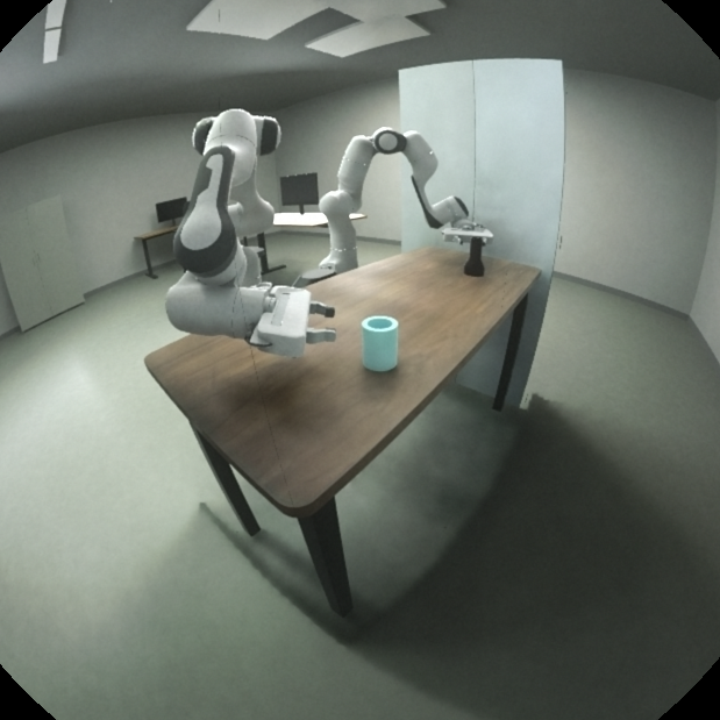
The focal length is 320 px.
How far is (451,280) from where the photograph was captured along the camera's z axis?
1034mm

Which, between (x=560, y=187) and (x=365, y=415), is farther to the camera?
(x=560, y=187)

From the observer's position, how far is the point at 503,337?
1.502m

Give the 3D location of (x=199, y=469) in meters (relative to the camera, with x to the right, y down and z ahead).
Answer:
(-0.725, 0.496, 1.286)

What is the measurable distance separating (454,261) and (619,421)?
132.3 centimetres

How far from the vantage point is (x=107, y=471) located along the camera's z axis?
1209 mm

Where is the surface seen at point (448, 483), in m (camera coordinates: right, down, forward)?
(0.359, 0.500, 1.218)

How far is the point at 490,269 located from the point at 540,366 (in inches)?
42.60

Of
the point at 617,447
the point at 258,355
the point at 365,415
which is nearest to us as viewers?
the point at 365,415

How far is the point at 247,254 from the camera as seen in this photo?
940 millimetres

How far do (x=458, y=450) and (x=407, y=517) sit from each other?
41.9 centimetres

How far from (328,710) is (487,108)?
2.197m

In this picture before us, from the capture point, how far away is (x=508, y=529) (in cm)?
99.7

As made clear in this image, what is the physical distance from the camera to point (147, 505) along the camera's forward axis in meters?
1.083

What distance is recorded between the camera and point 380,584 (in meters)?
0.869

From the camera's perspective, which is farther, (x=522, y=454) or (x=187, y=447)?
(x=187, y=447)

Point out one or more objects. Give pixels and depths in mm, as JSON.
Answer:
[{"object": "light blue hollow cylinder", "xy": [383, 337], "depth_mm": 545}]

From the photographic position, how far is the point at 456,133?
1.178 meters
